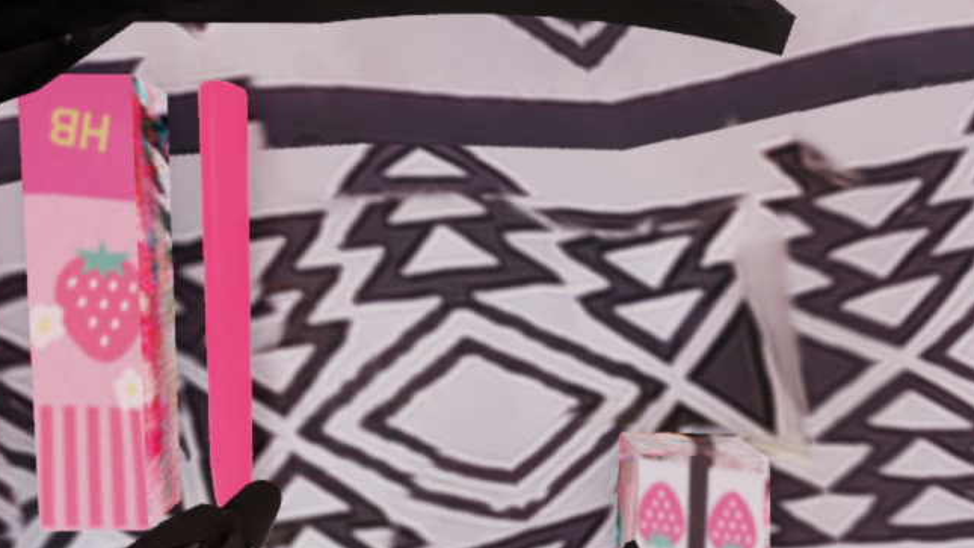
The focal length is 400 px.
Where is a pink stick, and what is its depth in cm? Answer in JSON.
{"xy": [237, 456], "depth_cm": 15.6}
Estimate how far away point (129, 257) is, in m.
0.147
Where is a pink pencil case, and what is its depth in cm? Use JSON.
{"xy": [107, 307], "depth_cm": 14.8}
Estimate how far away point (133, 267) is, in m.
0.148
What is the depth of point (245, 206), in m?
0.155
